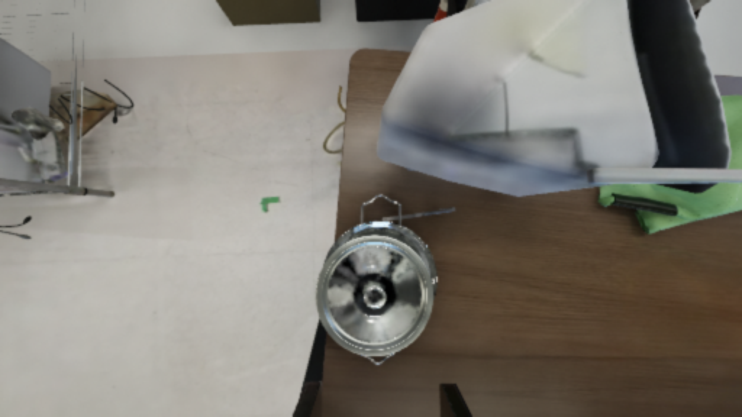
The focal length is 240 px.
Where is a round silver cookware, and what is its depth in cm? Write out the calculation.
Location: (393, 306)
Opposite edges: (374, 234), (374, 355)
Span in the image = 355 - 234 = 121 px
Physical span ≈ 9.8 cm
Depth = focal length · physical span / span in the image = 240 · 9.8 / 121 = 19.4 cm
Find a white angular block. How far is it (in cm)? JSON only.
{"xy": [587, 84], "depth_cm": 11.3}
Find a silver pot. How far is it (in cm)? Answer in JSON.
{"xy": [428, 257], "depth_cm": 20.7}
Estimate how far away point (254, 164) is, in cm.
96.3
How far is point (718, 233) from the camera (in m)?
0.238
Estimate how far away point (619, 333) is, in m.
0.232
